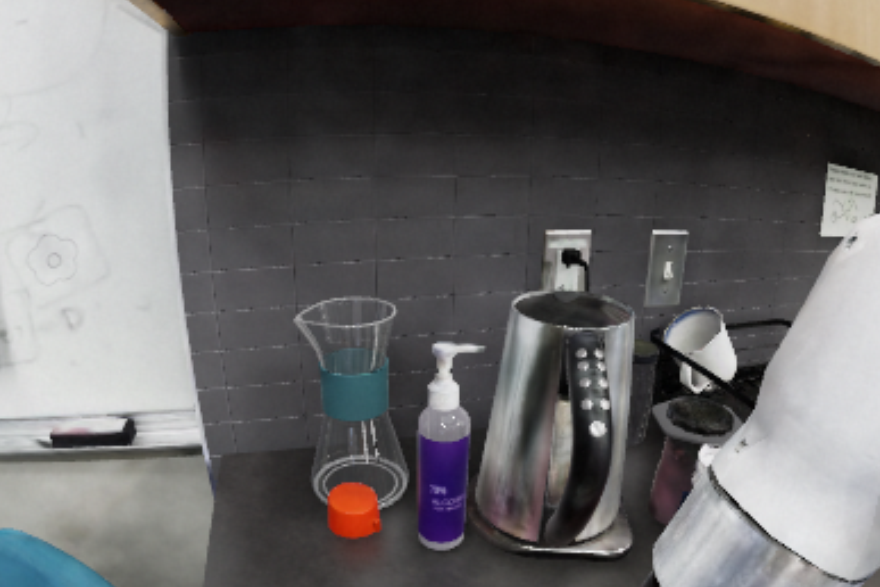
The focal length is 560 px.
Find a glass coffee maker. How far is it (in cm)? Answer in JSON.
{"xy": [358, 337], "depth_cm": 52.9}
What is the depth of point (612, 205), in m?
0.693
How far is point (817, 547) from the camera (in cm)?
15.0
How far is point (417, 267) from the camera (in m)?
0.660
